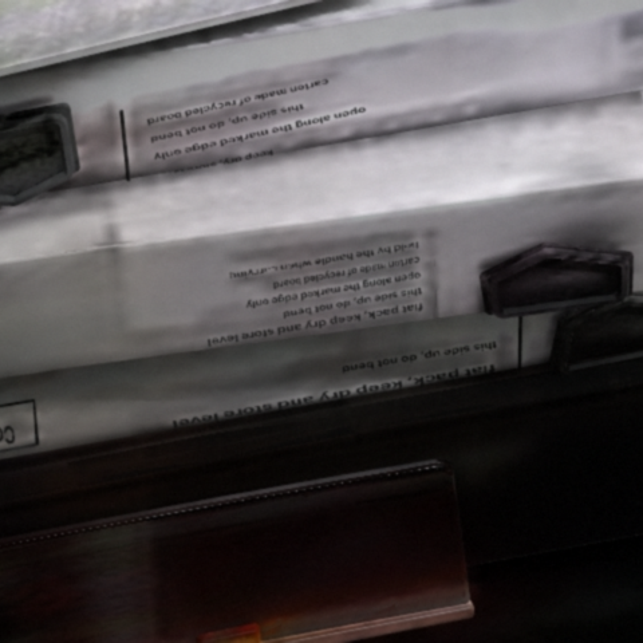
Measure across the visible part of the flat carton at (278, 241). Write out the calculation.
Actual size ≈ 5.8 cm
Opposite edges: (264, 155), (295, 337)
Apparent size = √((295 - 264)² + (337 - 155)²) = 185 px
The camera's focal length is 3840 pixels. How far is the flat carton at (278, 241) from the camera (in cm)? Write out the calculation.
Depth = focal length · actual size / apparent size = 3840 · 5.8 / 185 = 120.4 cm
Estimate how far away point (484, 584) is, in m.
1.340
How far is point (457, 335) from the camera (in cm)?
124.4
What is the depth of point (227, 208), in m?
1.173
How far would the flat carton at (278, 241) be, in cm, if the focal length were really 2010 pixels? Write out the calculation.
Depth = focal length · actual size / apparent size = 2010 · 5.8 / 185 = 63.0 cm
